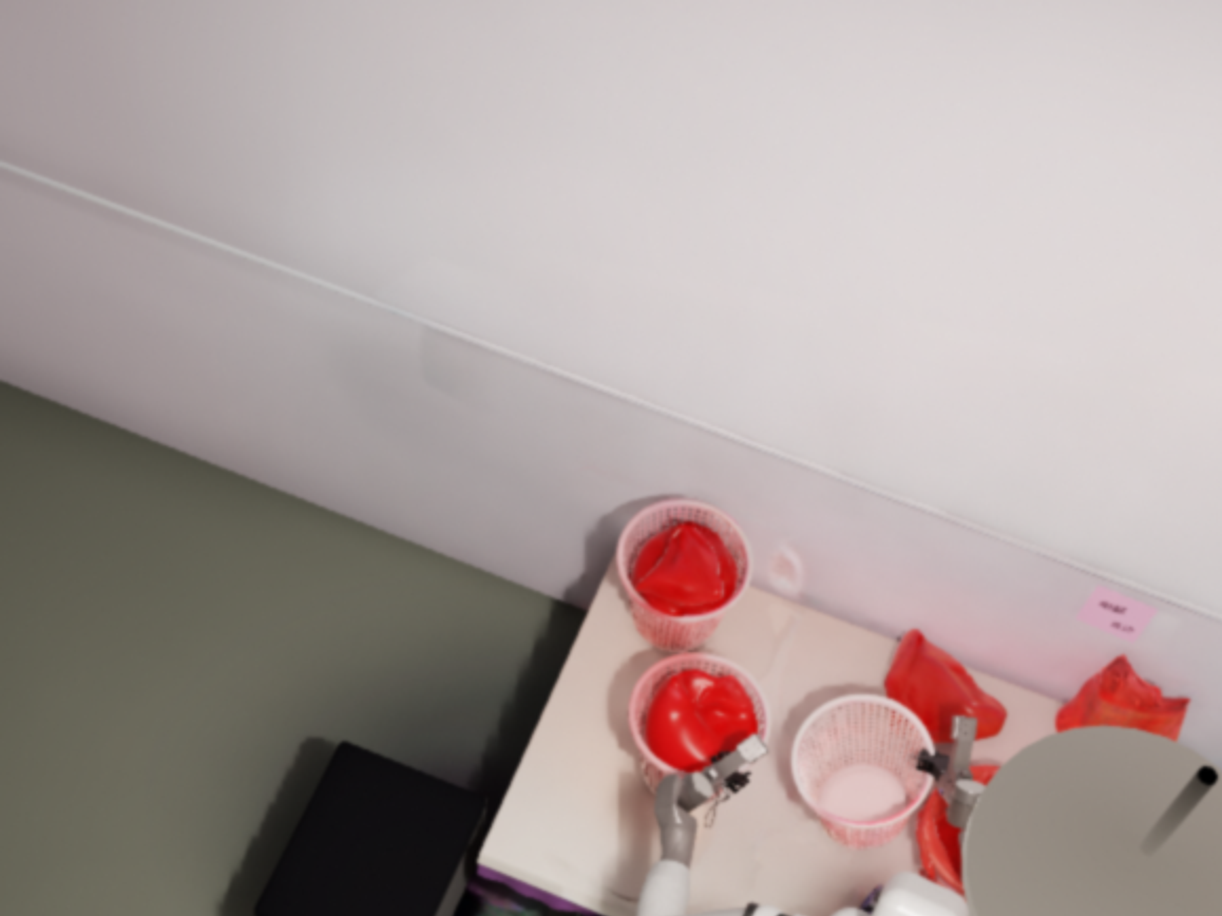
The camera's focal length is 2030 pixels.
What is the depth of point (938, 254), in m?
3.604
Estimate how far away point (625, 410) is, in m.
4.350
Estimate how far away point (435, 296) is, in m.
4.252
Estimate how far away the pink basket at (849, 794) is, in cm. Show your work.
Real span ≈ 30.1 cm
Edges: (810, 714), (910, 814)
Span in the image = √((910 − 810)² + (814 − 714)²) = 141 px
Distance from the camera = focal length × real span / span in the image = 2030 × 30.1 / 141 = 433.4 cm
